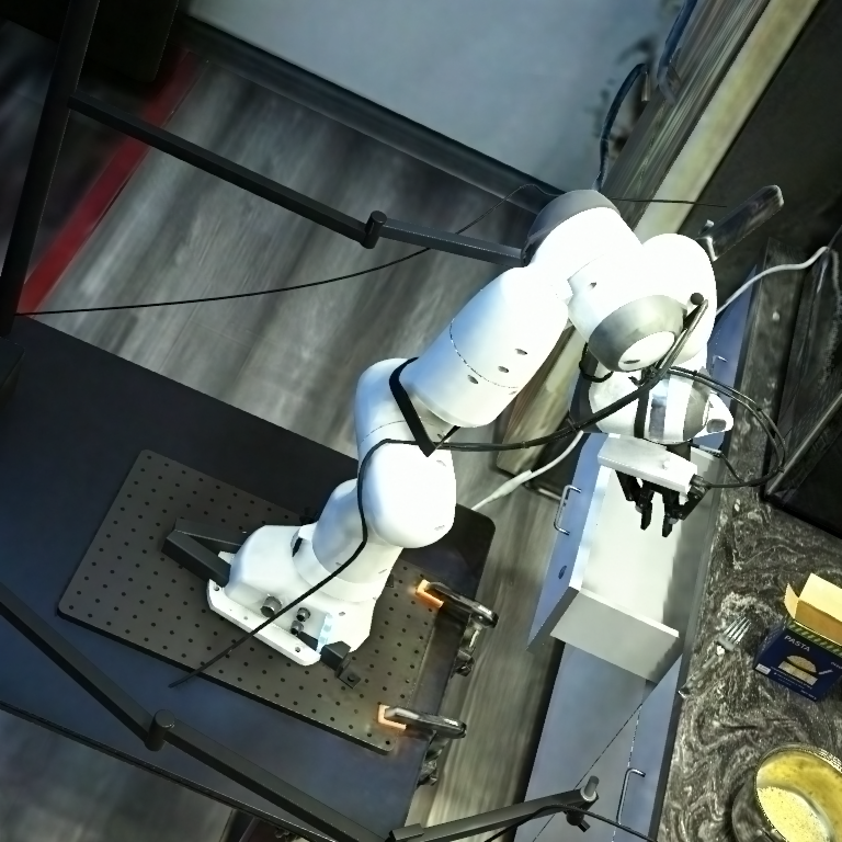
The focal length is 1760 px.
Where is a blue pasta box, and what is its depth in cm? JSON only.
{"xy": [811, 672], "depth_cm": 252.2}
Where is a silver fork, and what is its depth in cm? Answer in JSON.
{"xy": [683, 691], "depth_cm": 247.6}
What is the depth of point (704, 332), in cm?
206.1
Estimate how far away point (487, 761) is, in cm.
338.1
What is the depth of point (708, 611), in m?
2.605
